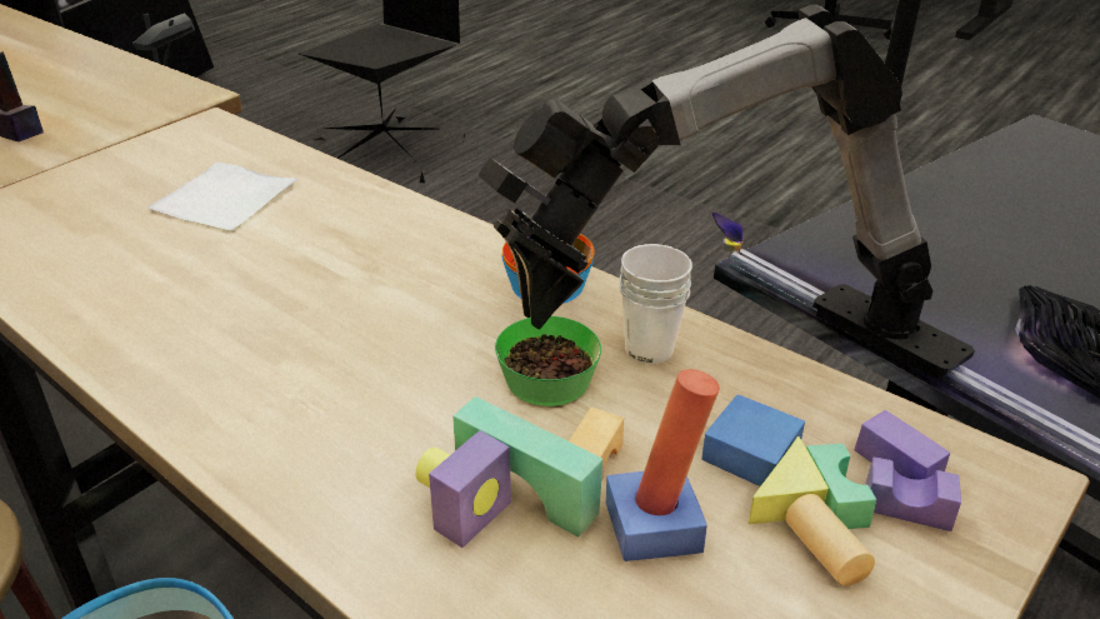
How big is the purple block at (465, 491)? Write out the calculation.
Actual size ≈ 10.2 cm
Opposite edges: (432, 523), (509, 451)
Apparent size = √((509 - 432)² + (523 - 451)²) = 105 px
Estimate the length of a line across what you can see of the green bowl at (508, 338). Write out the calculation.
Actual size ≈ 11.3 cm
Opposite edges: (499, 361), (598, 361)
Apparent size = 598 - 499 = 99 px
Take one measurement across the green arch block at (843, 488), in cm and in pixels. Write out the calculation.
Actual size ≈ 8.6 cm
Opposite edges: (817, 445), (866, 527)
Apparent size = √((866 - 817)² + (527 - 445)²) = 96 px
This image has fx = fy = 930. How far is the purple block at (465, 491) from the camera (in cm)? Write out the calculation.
Distance from the camera = focal length × actual size / apparent size = 930 × 10.2 / 105 = 90.3 cm
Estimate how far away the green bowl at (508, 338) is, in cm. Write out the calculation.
Distance from the camera = focal length × actual size / apparent size = 930 × 11.3 / 99 = 106.2 cm
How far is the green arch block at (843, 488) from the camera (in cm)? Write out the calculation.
Distance from the camera = focal length × actual size / apparent size = 930 × 8.6 / 96 = 83.3 cm
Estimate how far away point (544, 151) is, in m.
1.005
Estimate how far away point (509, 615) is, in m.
0.816
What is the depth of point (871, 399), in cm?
102.9
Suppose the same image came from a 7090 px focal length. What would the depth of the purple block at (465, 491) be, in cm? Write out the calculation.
Distance from the camera = focal length × actual size / apparent size = 7090 × 10.2 / 105 = 688.7 cm
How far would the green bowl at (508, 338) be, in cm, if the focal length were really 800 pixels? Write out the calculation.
Distance from the camera = focal length × actual size / apparent size = 800 × 11.3 / 99 = 91.3 cm
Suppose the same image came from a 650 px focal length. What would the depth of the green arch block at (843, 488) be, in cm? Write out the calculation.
Distance from the camera = focal length × actual size / apparent size = 650 × 8.6 / 96 = 58.2 cm
